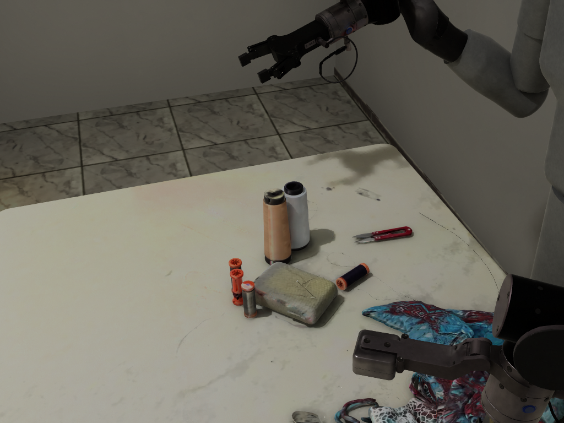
Looking at this photo, what's the depth of the measuring tape near (297, 417)? Measure in centimeters.
89.3 cm
Can you tell how far the peach thread cone near (272, 207) is from the camera? Measure in centimeters.
109.8 cm
At what distance from the camera does the pincushion near (286, 293) appear? Measure in centimeters.
104.7 cm
Quick one: depth of the grey thread spool near (251, 310)? Measure in centimeters.
104.9 cm
What margin of depth does the spot at (481, 75) have over the spot at (556, 204)? Measure in centimeters.
19.4 cm
